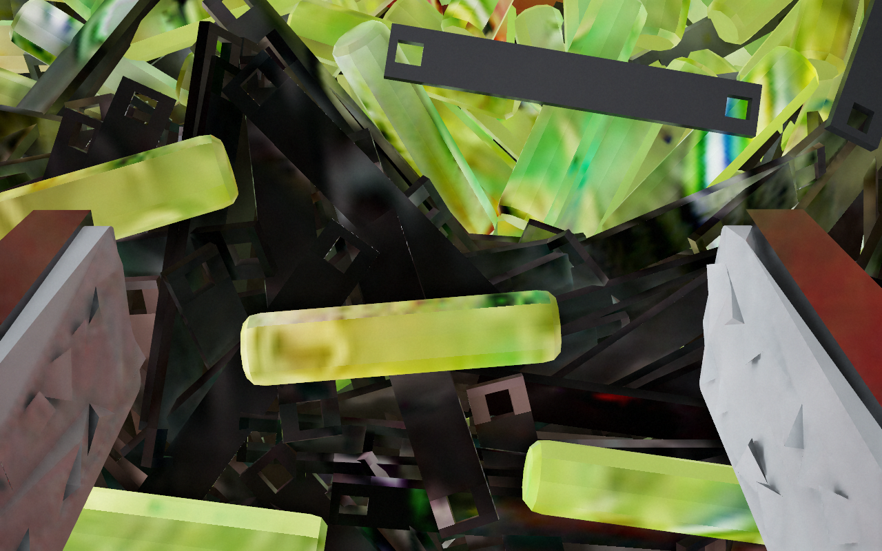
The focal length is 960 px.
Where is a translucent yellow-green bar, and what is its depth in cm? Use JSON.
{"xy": [490, 332], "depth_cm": 11.2}
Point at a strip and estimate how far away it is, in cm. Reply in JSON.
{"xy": [572, 81], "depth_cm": 13.4}
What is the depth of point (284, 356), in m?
0.11
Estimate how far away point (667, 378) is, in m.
0.13
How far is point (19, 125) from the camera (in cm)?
15.1
